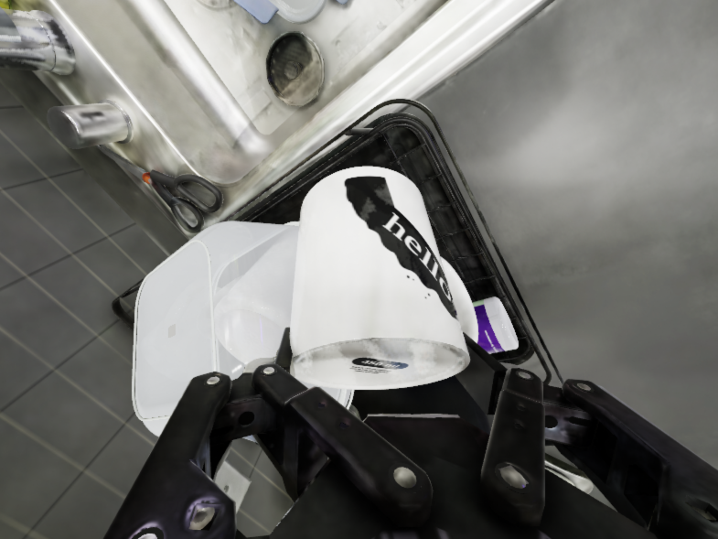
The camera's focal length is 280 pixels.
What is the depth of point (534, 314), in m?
0.32
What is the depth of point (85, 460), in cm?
28.8
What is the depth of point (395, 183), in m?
0.16
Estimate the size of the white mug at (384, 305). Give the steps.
True size ≈ 12.8 cm
Edges: (384, 167), (384, 389)
Size in pixels = 389 − 167 = 222 px
